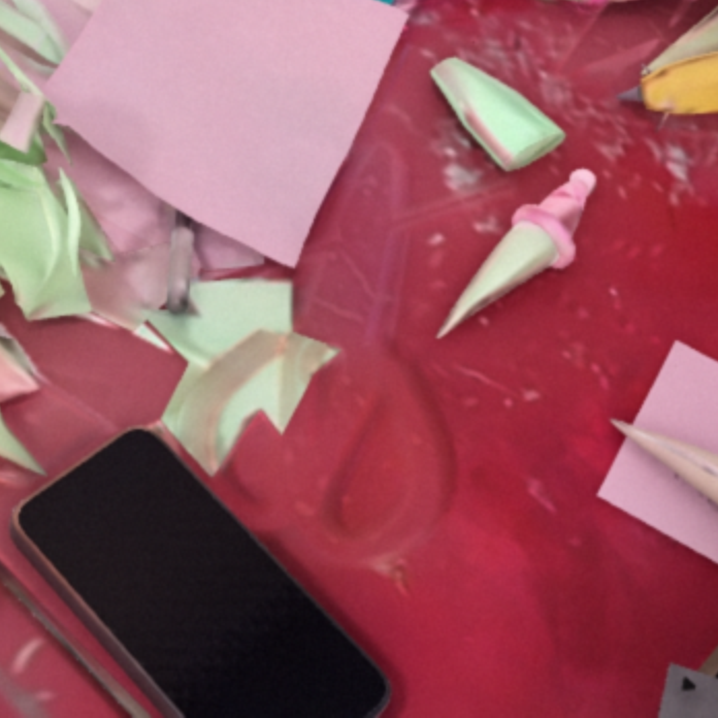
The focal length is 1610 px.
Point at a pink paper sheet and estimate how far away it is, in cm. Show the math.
Location: (254, 108)
Endpoints: (91, 20), (352, 141)
Span in the image = sqrt((352 - 91)^2 + (141 - 20)^2) = 288 px
Actual span: about 15.0 cm
Distance = focal length * actual span / span in the image = 1610 * 15.0 / 288 = 83.9 cm
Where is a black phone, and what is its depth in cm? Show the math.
Location: (128, 537)
Endpoints: (128, 676), (265, 547)
Span in the image = sqrt((265 - 128)^2 + (676 - 547)^2) = 188 px
Actual span: about 8.1 cm
Distance = focal length * actual span / span in the image = 1610 * 8.1 / 188 = 69.4 cm
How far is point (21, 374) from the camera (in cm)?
72.5
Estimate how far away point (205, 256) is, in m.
0.786
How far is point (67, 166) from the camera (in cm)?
79.6
